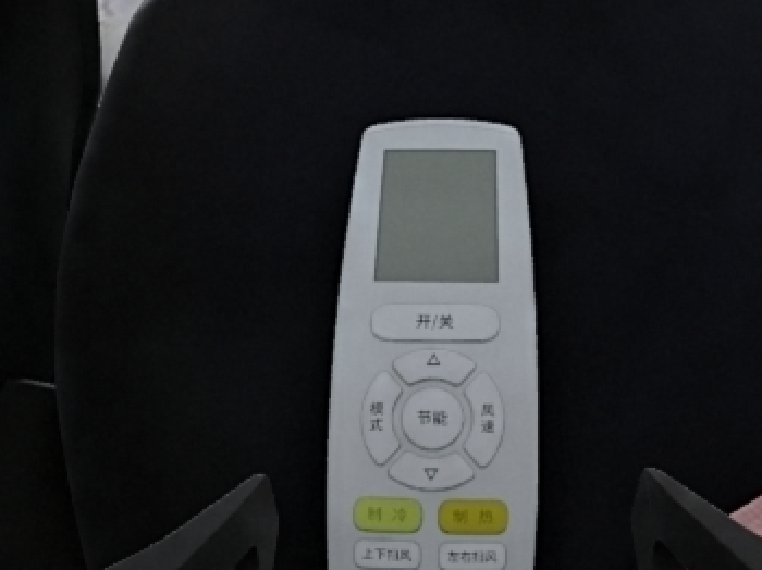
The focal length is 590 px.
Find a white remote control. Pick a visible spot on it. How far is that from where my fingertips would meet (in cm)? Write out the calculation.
Where the fingertips would meet: pixel (453, 501), depth ≈ 11.4 cm
White remote control: pixel (462, 497), depth ≈ 13.4 cm
Ahead = object depth - fingertip depth = 13.4 - 11.4 = 2.0 cm
Right of the fingertips ≈ 0.2 cm
Down from the fingertips ≈ 0.5 cm
Distance = √(ahead² + right² + down²) = √(2.0² + 0.2² + 0.5²) = 2.1 cm
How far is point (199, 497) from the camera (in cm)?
15.8
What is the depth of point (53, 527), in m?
0.16
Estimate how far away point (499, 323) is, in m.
0.15
